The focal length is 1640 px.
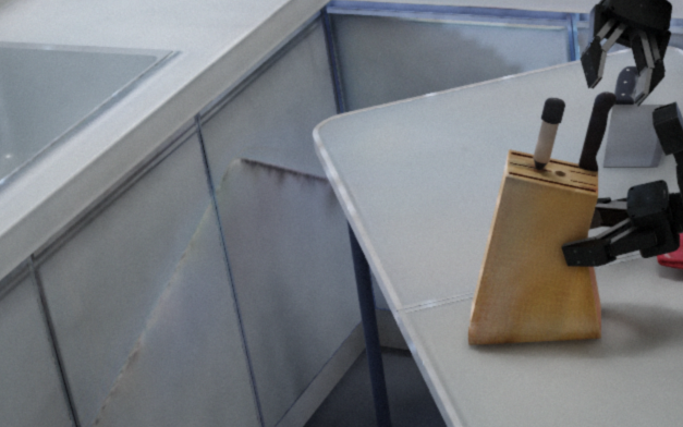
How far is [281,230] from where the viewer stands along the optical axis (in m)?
2.810

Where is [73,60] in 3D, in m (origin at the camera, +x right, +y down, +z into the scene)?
(-0.432, -0.247, 2.646)

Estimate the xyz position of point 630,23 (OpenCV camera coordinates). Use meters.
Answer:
(0.341, -0.225, 1.924)

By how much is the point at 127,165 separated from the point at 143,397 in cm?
37.4

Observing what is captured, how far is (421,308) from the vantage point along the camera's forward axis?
2018 mm

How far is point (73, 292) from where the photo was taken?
2.295 m

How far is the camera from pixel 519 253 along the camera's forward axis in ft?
6.101

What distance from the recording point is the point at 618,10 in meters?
1.919

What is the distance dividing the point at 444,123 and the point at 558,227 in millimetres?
660

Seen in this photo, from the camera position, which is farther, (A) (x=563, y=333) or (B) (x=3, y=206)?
(B) (x=3, y=206)

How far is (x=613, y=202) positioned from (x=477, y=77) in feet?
3.021

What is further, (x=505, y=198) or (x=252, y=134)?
(x=252, y=134)

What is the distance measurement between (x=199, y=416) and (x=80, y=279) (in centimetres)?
41.8

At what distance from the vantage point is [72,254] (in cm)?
228.5

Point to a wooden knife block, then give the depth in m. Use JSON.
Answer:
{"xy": [532, 276], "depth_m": 1.871}

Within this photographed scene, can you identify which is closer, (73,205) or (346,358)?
(73,205)

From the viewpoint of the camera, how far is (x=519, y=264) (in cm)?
186.6

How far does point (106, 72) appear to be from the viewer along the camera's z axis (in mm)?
2627
